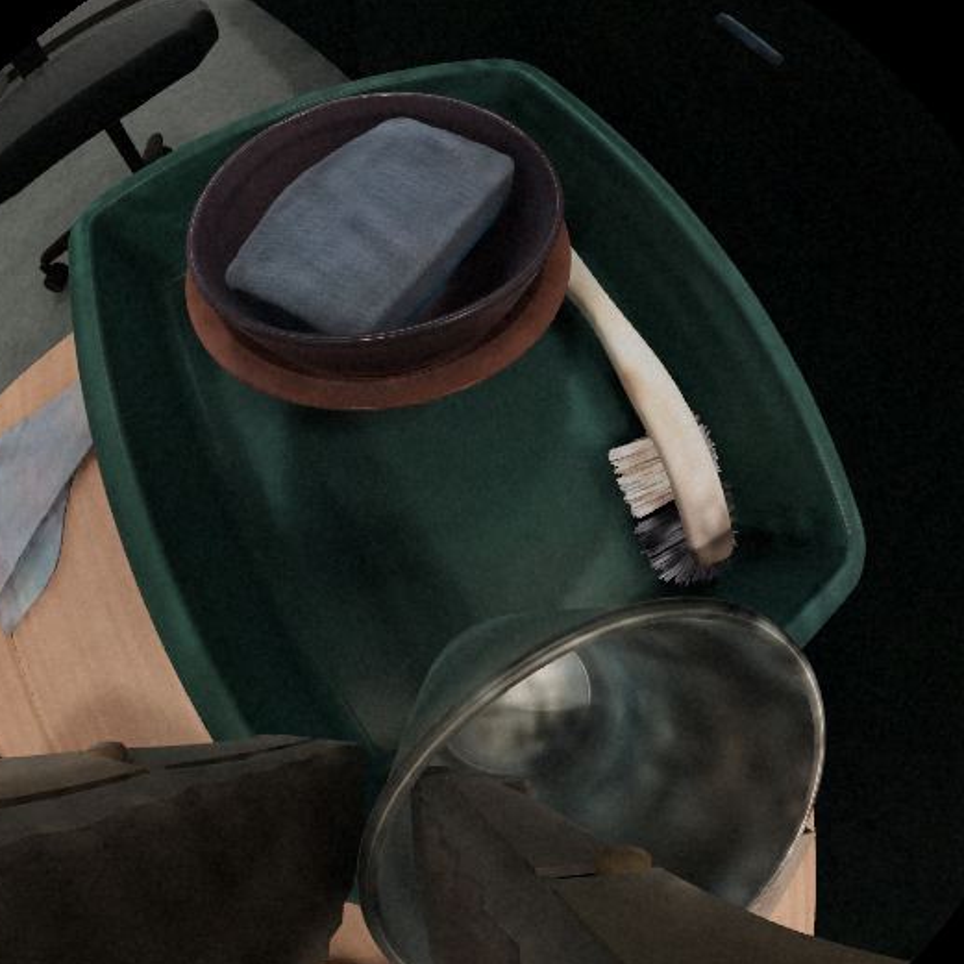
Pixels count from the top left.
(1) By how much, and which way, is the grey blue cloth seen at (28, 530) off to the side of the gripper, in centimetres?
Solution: Left 23.8cm.
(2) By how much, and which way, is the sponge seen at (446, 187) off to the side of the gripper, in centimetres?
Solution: Right 0.9cm.
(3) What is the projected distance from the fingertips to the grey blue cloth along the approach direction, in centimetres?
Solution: Around 11.3cm.
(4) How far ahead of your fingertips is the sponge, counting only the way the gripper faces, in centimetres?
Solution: Around 6.6cm.
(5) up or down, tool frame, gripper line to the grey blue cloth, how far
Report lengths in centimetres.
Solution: Up 5.4cm.
